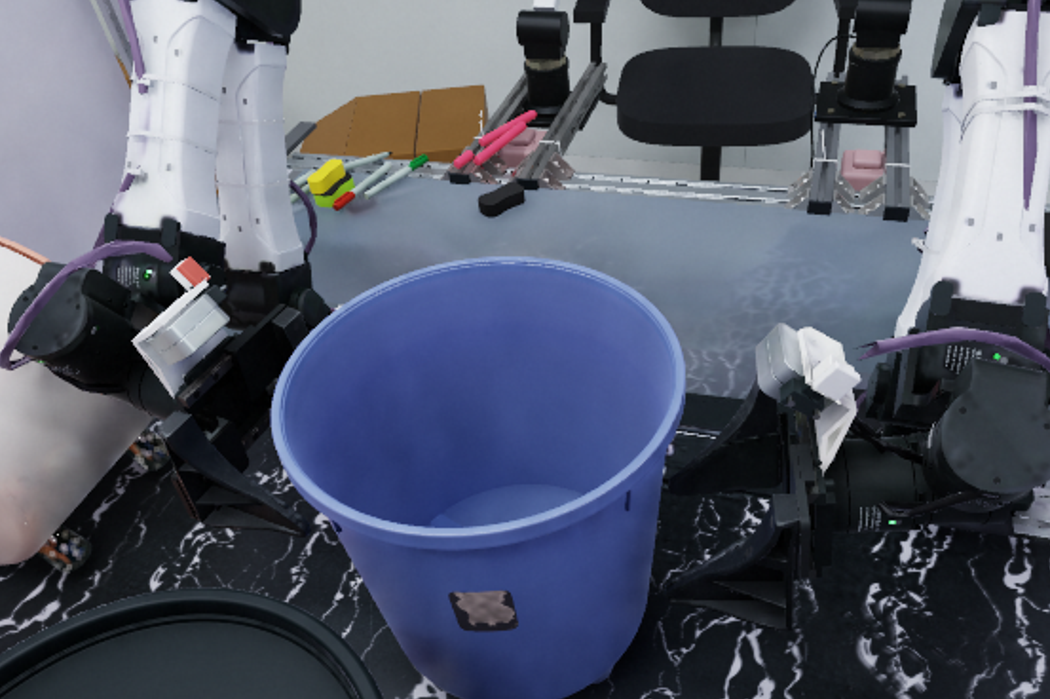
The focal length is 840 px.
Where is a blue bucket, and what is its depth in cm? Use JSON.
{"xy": [519, 382], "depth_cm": 66.2}
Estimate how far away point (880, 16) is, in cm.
116.0
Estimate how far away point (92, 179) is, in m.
0.99
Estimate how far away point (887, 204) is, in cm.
107.8
